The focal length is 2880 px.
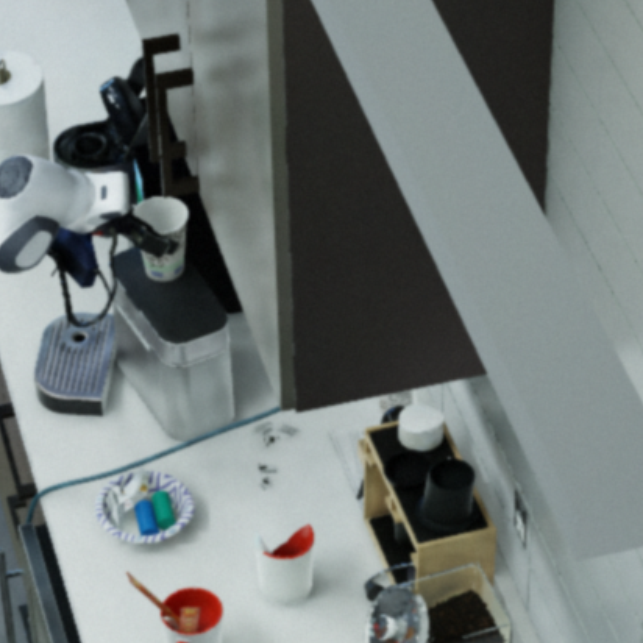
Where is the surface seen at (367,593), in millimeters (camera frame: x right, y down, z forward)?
(68, 405, 4289)

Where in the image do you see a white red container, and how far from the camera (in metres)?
[291, 579], 4.257 metres

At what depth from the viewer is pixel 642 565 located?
3533 millimetres

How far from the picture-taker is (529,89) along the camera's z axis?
3489 millimetres

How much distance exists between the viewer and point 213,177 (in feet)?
12.883

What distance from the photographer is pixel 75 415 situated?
4603 millimetres

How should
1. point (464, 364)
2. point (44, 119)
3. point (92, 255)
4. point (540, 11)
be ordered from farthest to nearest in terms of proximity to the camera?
point (44, 119) → point (92, 255) → point (464, 364) → point (540, 11)

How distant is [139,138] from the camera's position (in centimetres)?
458.0

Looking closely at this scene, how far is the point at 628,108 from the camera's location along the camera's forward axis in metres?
3.225

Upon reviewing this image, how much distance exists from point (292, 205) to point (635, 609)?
26.16 inches

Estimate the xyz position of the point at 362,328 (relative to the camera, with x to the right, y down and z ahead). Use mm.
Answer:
(53, 9, 3679)

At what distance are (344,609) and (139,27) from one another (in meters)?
0.927

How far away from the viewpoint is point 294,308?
3622mm

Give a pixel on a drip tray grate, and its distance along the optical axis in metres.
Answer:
[85, 347], 4.662 metres

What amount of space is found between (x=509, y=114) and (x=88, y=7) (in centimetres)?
204.7

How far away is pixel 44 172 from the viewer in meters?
4.218

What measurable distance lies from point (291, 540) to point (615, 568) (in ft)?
2.553

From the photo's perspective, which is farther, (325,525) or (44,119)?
(44,119)

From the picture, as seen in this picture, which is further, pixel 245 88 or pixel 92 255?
pixel 92 255
